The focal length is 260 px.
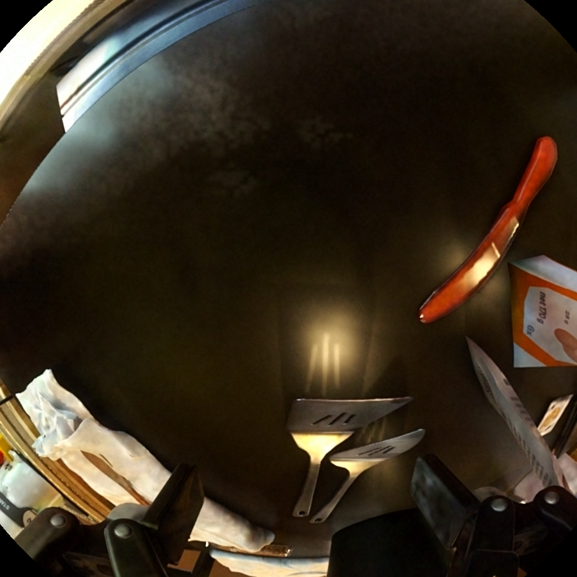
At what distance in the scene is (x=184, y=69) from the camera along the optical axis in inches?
3.81

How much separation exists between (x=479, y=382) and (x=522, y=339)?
0.166 ft

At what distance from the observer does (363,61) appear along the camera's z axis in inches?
3.74

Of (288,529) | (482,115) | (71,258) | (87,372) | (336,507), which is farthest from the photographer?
(288,529)

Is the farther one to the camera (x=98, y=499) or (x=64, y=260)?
(x=98, y=499)

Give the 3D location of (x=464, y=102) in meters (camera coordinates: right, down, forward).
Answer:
(0.103, -0.109, 0.098)

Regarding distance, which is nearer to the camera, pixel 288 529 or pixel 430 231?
pixel 430 231

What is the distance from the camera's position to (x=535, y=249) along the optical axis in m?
0.124

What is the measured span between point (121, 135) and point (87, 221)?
5.8 centimetres

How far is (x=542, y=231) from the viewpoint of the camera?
0.392 ft

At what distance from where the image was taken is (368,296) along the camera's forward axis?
0.138 meters

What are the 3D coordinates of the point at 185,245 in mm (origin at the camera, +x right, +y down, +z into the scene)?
(-56, -23, 130)

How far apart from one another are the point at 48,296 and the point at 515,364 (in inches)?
15.56

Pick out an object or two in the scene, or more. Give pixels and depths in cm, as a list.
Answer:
- orange plastic knife (547, 157): 9.3 cm
- silver slotted turner (309, 436): 17.4 cm
- small white packet (546, 418): 18.6 cm
- pointed cake server (344, 460): 18.6 cm

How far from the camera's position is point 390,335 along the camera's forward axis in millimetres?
146

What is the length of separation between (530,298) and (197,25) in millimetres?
651

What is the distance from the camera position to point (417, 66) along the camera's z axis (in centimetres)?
9.3

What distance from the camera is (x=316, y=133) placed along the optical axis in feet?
0.363
